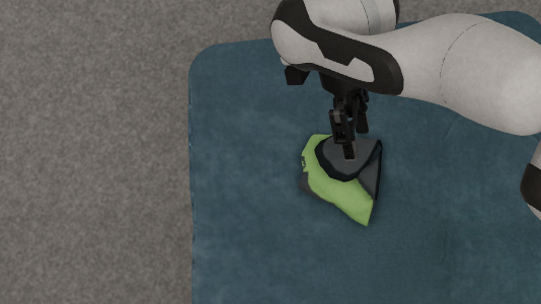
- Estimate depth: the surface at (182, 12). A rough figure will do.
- ~2.4m
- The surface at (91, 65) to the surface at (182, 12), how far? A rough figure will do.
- ~0.3m
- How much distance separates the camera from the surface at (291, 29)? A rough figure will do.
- ~1.0m
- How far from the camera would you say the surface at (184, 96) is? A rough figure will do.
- ~2.3m
